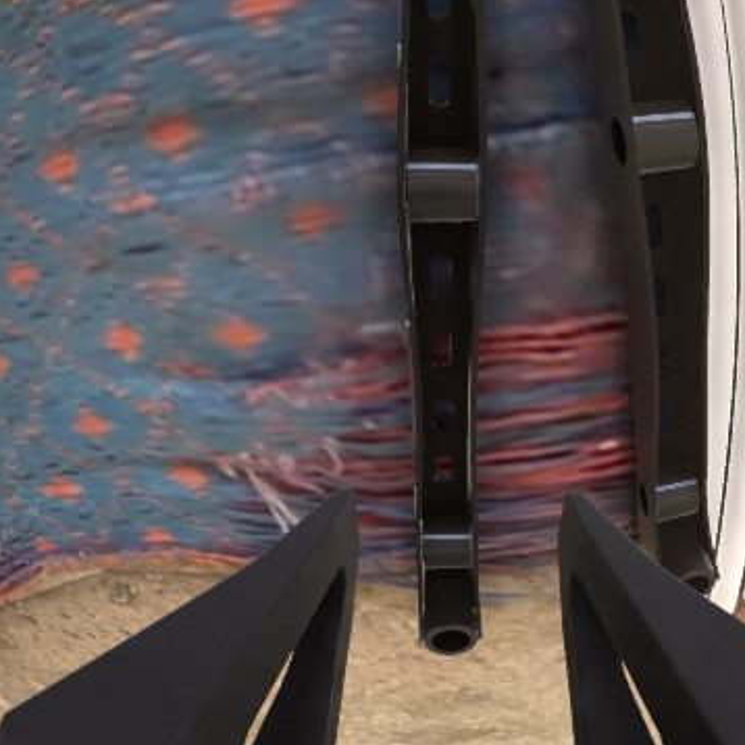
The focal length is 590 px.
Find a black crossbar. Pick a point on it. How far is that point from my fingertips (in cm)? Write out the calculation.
Where the fingertips would meet: pixel (458, 516), depth ≈ 11.1 cm
Black crossbar: pixel (433, 138), depth ≈ 13.5 cm
Forward = object depth - fingertip depth = 13.5 - 11.1 = 2.4 cm
Right of the fingertips ≈ -0.6 cm
Down from the fingertips ≈ -8.8 cm
Total distance = √(forward² + right² + down²) = √(2.4² + (-0.6)² + (-8.8)²) = 9.1 cm
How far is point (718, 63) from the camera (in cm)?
11.7
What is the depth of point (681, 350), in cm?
17.4
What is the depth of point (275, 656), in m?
0.063
